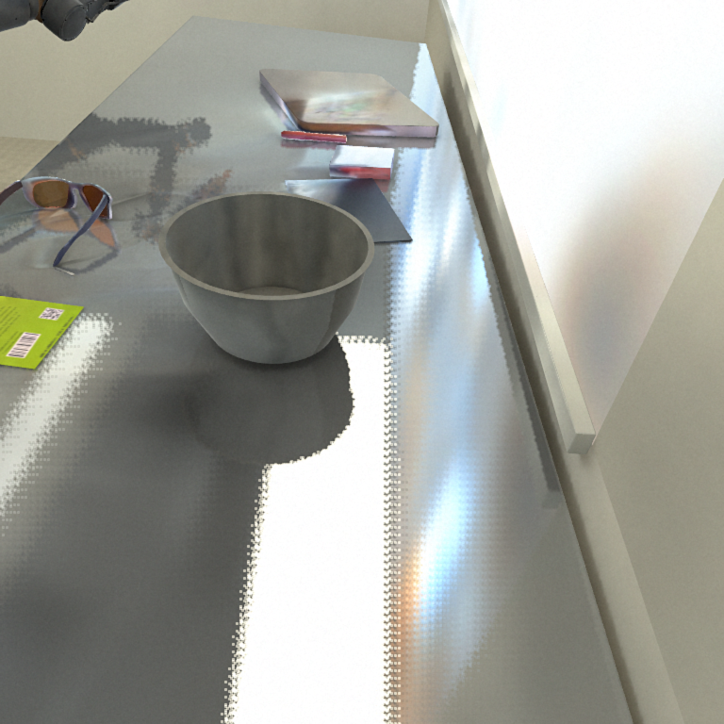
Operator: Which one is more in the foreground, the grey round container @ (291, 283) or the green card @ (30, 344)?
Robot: The green card
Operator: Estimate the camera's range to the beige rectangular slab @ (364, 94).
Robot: About 135.6 centimeters
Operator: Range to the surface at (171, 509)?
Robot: About 51.4 centimeters
